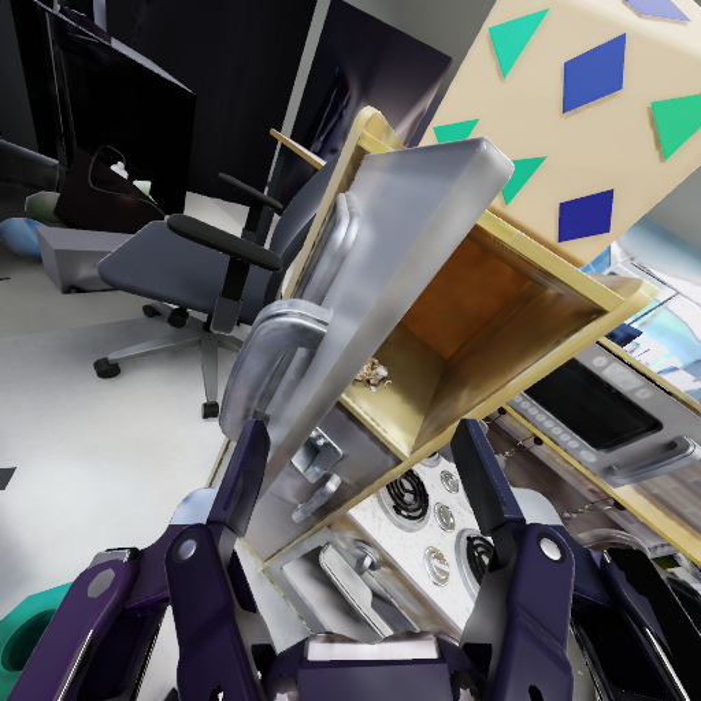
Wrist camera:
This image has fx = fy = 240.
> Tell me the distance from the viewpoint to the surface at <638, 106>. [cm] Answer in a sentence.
The camera is separated from the surface at <638, 106> by 15.1 centimetres.
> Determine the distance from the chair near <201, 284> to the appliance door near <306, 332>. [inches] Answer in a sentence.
The actual distance between the chair near <201, 284> and the appliance door near <306, 332> is close to 32.8 inches.
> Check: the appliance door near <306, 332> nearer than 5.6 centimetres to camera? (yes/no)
No
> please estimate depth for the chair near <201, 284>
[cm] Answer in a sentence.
The chair near <201, 284> is at a depth of 76.0 centimetres.
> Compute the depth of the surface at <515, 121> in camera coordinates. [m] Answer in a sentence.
In this image, the depth of the surface at <515, 121> is roughly 0.180 metres.
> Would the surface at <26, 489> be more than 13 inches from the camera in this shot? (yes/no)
Yes
